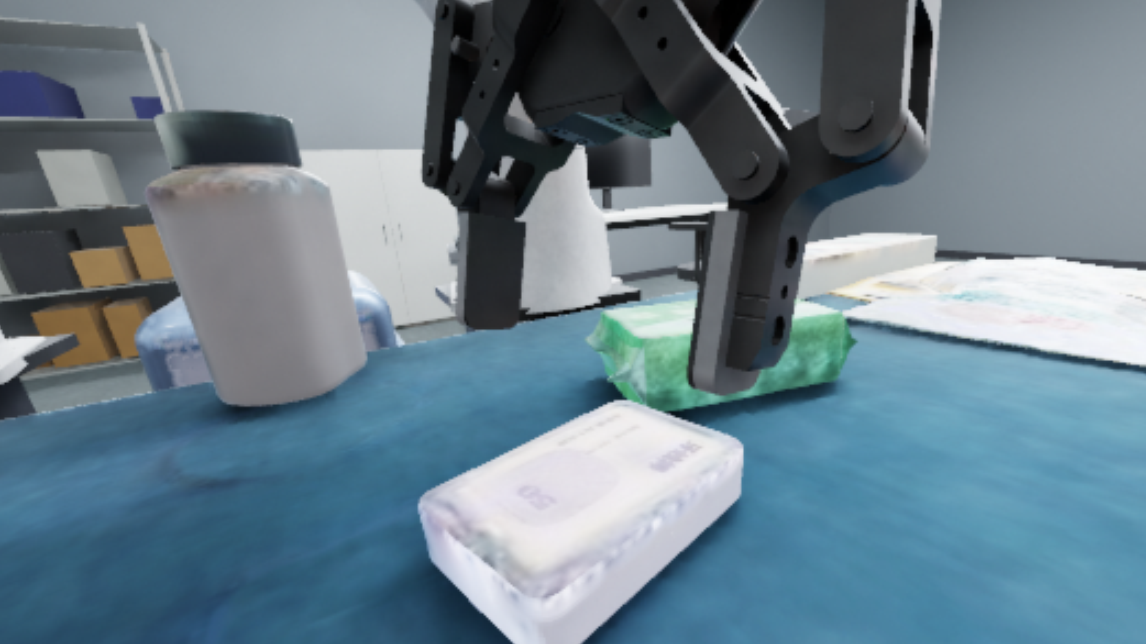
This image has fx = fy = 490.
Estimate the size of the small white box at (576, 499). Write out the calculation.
Real size ~ 9.0 cm
Endpoints: (468, 599), (669, 415)
Apparent size = sqrt((669 - 468)**2 + (599 - 415)**2) = 273 px
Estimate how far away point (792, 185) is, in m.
0.090
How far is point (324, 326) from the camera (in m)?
0.285
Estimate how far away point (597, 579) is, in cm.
11.5
